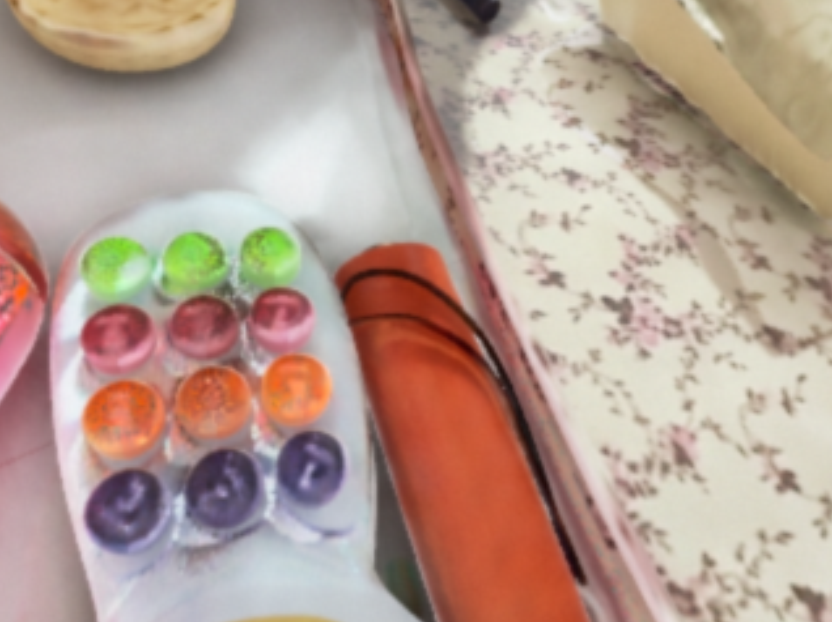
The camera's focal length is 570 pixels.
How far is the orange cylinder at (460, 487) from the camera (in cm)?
12.7
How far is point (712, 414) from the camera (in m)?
0.153
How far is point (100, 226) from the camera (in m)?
0.137
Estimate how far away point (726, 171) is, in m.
0.209
